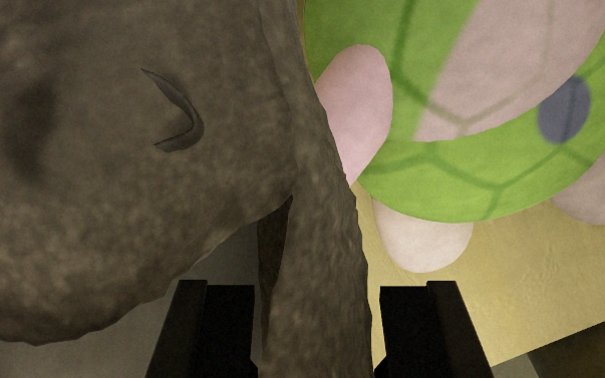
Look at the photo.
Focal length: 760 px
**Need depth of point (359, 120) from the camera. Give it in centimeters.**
31.1 cm, roughly.

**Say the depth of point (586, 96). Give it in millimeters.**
That's 336 mm.

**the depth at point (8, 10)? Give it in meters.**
I'd estimate 0.097 m.

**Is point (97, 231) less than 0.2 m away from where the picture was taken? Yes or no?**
yes

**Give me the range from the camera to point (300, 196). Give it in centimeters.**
It's roughly 11.4 cm from the lens.

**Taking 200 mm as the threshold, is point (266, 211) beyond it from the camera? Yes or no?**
no

